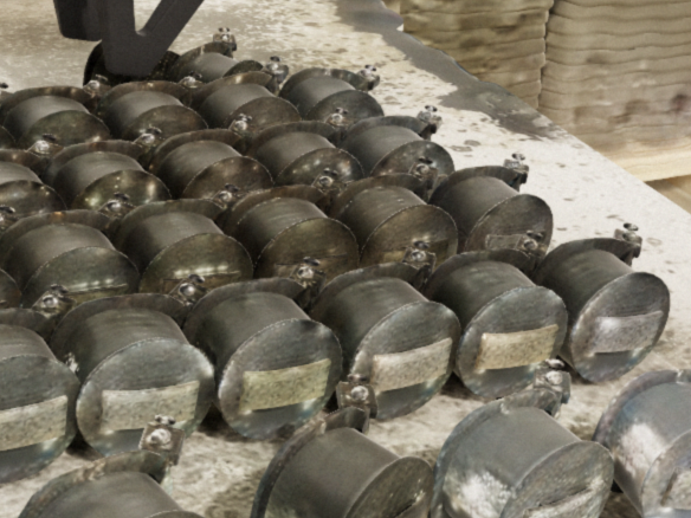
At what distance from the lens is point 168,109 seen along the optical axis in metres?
0.42

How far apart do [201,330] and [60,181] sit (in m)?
0.09

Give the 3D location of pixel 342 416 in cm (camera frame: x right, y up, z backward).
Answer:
(-0.1, -3.1, -27.1)

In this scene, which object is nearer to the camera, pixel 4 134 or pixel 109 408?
pixel 109 408

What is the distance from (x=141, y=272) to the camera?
0.34m

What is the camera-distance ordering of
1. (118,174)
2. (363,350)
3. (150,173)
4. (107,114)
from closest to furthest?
(363,350) → (118,174) → (150,173) → (107,114)

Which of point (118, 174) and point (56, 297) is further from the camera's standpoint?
point (118, 174)

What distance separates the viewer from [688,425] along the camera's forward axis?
28.1 cm

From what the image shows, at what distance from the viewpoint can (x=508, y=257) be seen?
1.128ft

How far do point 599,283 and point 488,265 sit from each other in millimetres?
28

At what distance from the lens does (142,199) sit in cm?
37.8

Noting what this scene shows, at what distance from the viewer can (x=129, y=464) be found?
0.25 metres

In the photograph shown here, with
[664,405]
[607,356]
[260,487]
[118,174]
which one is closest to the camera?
[260,487]

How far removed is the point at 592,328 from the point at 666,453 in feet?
0.21

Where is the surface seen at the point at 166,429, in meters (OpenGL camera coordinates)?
(-0.034, -0.033, -0.261)

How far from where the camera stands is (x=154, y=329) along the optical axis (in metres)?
0.30

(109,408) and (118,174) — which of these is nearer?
(109,408)

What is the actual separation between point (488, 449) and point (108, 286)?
11.2 centimetres

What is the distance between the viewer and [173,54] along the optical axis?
469 mm

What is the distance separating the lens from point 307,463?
0.26 metres

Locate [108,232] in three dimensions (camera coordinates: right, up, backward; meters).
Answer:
(-0.061, 0.007, -0.350)

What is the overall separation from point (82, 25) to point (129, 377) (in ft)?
0.71
